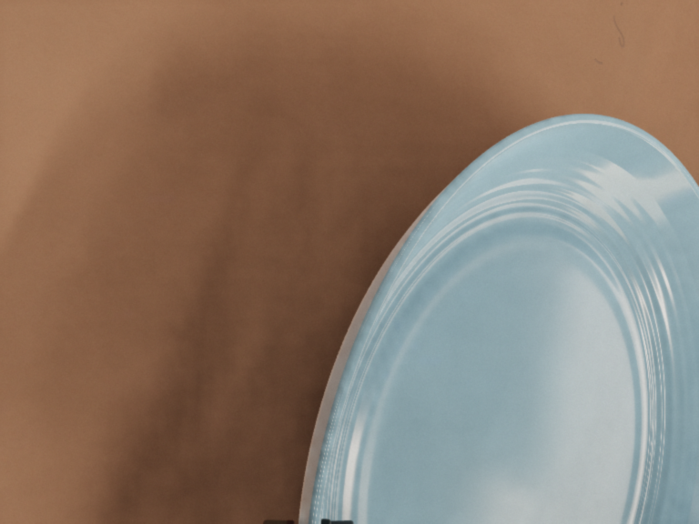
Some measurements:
| 3D distance between the point at 71,307 and the point at 517,515 | 5.4 inches |
| the point at 71,307 depth value | 7.2 inches |
| camera-to-point at 397,287 distance | 7.0 inches |
| nearer the camera, the point at 681,182 or the point at 56,483 | the point at 56,483 |
| distance camera to the point at 43,327 | 7.1 inches |
| the point at 517,515 camera distance | 8.5 inches |
| the point at 487,94 distance from viewpoint | 9.8 inches |
| point-to-point distance the point at 56,483–the point at 681,182 | 7.8 inches |
